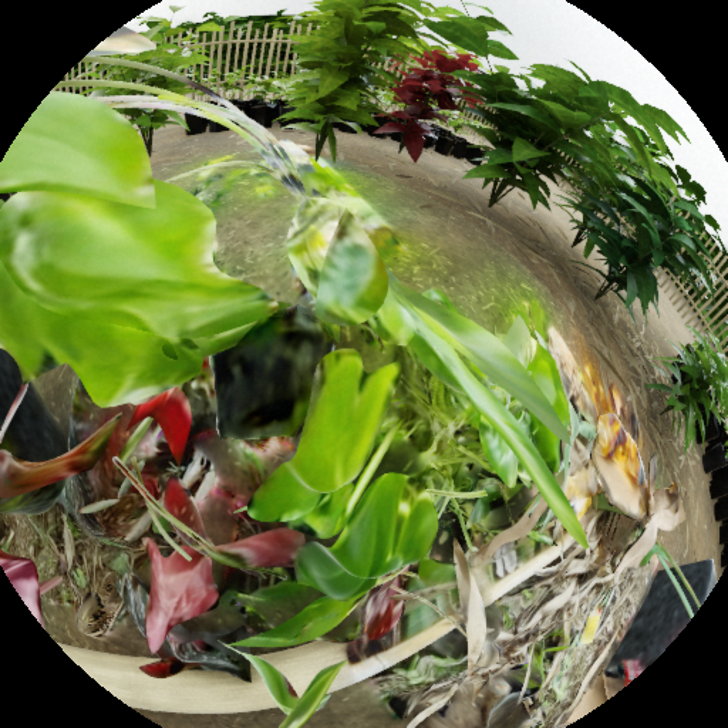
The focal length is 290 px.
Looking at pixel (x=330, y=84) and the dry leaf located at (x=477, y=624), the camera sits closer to the dry leaf located at (x=477, y=624).
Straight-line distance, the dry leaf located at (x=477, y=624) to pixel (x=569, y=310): 0.657m.
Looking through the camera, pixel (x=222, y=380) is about 0.218m away.
